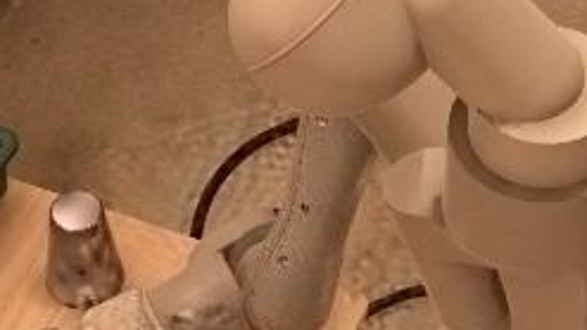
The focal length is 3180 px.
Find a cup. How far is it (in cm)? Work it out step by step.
Location: (74, 221)
Opposite edges: (47, 260), (113, 238)
Span in pixels = √((113 − 47)² + (260 − 238)²) = 70 px
Actual span ≈ 6.6 cm
Depth = focal length × actual span ÷ span in pixels = 3180 × 6.6 ÷ 70 = 299.8 cm
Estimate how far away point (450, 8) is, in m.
1.889
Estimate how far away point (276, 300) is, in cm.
268.7
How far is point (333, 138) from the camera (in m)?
2.618
